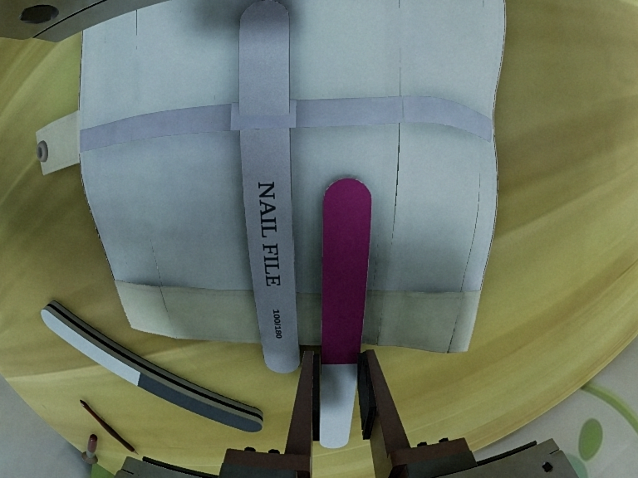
How far are the tips of the gripper jaws from the red handled powder brush located at (93, 443)? In metres, please. No need to be exact.
Estimated at 0.35 m.
